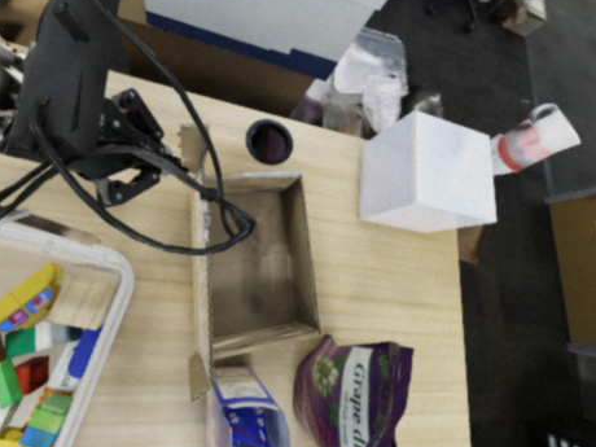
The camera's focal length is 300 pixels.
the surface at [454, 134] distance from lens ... 50.6 centimeters
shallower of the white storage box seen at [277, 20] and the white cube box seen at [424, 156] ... the white cube box
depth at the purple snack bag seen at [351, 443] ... 39.7 centimeters
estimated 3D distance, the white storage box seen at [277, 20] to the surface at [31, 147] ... 65.2 centimeters
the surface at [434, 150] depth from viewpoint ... 48.4 centimeters
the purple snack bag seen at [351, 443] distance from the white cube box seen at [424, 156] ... 40.2 centimeters
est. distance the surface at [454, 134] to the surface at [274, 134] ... 67.8 centimeters
